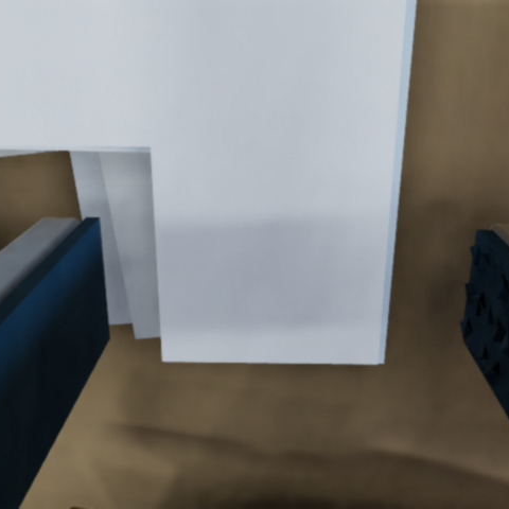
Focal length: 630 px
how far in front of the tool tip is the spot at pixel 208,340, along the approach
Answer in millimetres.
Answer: 9 mm
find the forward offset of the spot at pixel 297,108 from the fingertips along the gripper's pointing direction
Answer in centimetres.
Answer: 1 cm
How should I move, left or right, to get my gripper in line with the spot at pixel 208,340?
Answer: left
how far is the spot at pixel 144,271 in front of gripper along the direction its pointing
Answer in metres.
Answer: 0.02 m
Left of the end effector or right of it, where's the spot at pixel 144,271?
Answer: left
